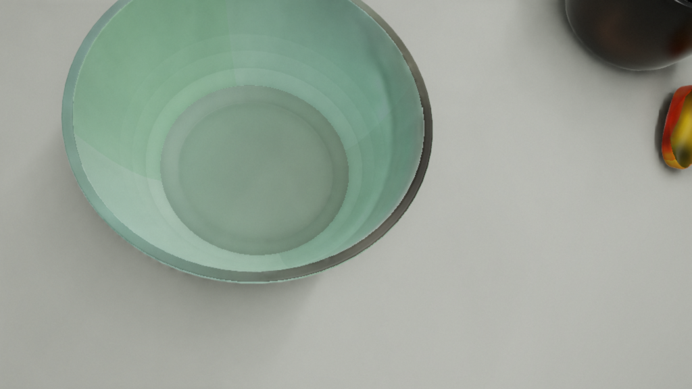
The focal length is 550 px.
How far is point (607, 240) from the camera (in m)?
0.341
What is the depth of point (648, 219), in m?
0.351
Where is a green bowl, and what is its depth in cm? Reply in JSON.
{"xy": [297, 152], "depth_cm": 32.6}
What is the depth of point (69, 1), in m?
0.339
